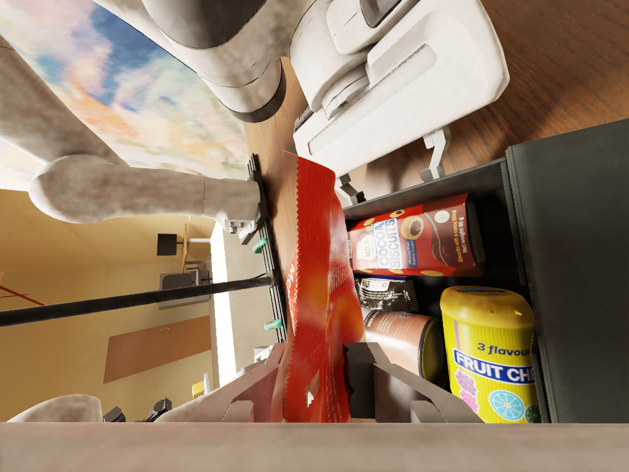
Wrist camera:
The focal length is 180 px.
Could you work out the distance between point [575, 191] and point [607, 128]?
A. 16 millimetres
B. 34 millimetres
B
Is point [583, 138] set back farther from the camera than the small black wrapped snack @ [406, 301]?
A. No
B. Yes
A
Which one is more distant from the lens: point [607, 128] or the red biscuit box @ [394, 250]?
A. the red biscuit box @ [394, 250]
B. point [607, 128]
A
distance from point [51, 309] to the small black wrapped snack @ [406, 301]?
A. 516 millimetres
B. 1083 millimetres
A
